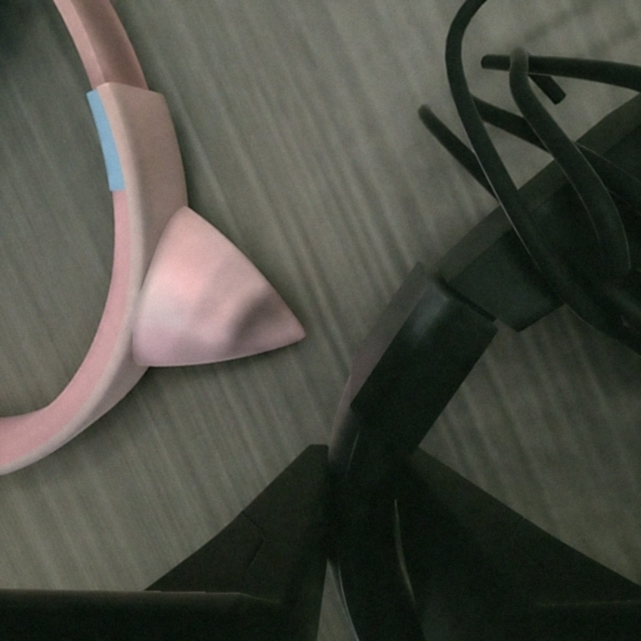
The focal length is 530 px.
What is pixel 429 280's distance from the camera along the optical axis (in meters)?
0.083

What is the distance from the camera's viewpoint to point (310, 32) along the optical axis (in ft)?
0.473

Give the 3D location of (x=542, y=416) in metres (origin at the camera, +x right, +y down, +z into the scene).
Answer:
(0.060, 0.026, 0.142)

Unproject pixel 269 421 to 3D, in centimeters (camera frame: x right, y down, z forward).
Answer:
(-1.6, 3.2, 16.6)

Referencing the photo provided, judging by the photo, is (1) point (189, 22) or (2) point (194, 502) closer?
(1) point (189, 22)

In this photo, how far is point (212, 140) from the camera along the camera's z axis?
0.157 meters

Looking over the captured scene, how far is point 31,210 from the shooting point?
180mm

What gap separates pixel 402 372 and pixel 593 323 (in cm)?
2.8

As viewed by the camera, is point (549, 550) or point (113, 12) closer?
point (549, 550)

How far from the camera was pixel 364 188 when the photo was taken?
0.146 meters

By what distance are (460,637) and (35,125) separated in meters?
0.187

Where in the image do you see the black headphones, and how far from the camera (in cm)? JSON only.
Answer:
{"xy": [522, 256], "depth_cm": 7.7}

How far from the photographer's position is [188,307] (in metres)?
0.140

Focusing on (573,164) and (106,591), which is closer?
(106,591)

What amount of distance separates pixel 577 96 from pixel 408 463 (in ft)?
0.324

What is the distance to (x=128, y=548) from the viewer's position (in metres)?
0.190

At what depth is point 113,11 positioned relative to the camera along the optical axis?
13.8 cm

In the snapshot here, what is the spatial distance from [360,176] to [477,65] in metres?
0.040
